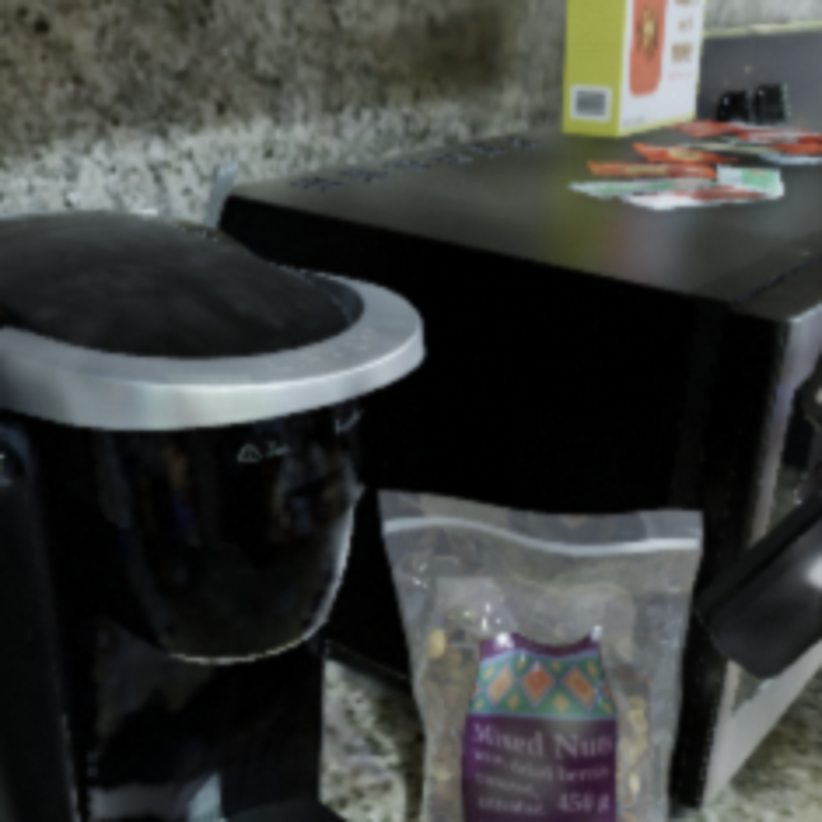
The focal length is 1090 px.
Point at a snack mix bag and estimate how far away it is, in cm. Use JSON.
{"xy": [564, 767], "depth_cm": 51.4}
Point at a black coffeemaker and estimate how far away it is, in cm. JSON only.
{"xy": [64, 666], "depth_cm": 41.1}
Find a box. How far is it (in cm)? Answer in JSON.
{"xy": [620, 5], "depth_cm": 75.8}
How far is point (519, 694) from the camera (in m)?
0.514
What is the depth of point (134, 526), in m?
0.353
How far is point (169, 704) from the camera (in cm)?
49.5
